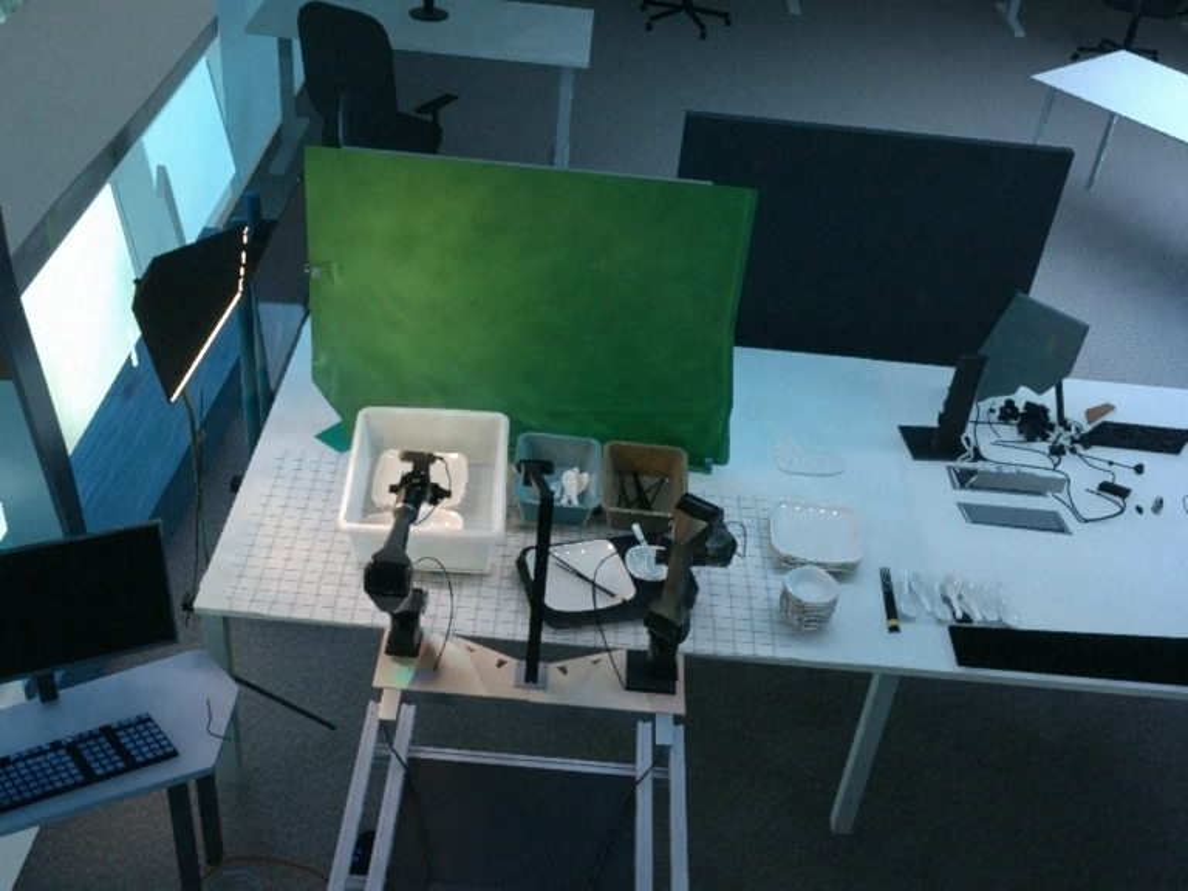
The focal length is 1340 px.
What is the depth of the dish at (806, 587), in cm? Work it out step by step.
True span: about 13.2 cm
Edges: (785, 584), (839, 584)
Span in the image = 839 - 785 = 54 px
Distance from the camera = focal length * true span / span in the image = 1340 * 13.2 / 54 = 327.6 cm
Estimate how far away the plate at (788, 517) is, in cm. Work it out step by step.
True span: about 23.9 cm
Edges: (770, 526), (861, 537)
Span in the image = sqrt((861 - 770)^2 + (537 - 526)^2) = 92 px
Distance from the camera = focal length * true span / span in the image = 1340 * 23.9 / 92 = 348.1 cm
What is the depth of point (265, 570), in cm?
327.7
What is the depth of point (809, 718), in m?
4.057
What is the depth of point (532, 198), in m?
3.302
